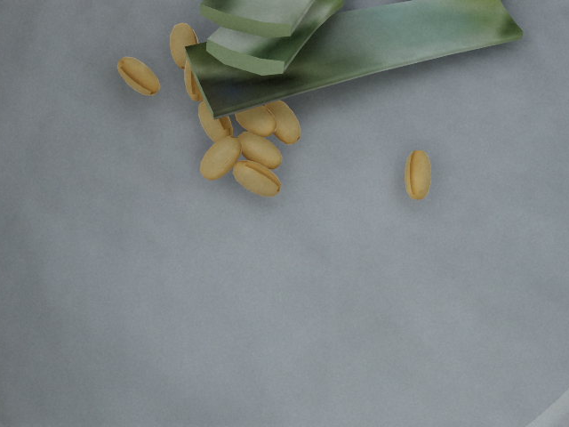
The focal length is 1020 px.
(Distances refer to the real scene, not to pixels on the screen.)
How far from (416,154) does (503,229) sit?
1.22 inches

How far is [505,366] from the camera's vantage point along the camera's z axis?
0.861 ft

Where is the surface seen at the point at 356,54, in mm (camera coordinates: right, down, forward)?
(19, -42, 268)

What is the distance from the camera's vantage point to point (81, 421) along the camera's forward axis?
0.841 ft

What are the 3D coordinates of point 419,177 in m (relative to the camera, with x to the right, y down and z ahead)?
(0.035, -0.009, 0.269)

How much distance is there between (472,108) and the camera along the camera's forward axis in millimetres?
283

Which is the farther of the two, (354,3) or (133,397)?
(354,3)

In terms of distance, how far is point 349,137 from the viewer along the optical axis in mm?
280

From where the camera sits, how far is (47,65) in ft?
0.933

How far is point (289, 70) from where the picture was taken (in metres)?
0.264

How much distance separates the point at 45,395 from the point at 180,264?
1.87 inches

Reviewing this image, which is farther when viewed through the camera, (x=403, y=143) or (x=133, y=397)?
(x=403, y=143)

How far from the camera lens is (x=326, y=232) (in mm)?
272

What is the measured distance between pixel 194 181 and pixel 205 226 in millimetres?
13

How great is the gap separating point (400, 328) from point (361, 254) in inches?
0.86

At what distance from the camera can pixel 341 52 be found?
0.268 meters

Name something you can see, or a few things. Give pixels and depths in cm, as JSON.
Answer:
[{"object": "soybean", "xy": [226, 152], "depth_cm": 26.8}]
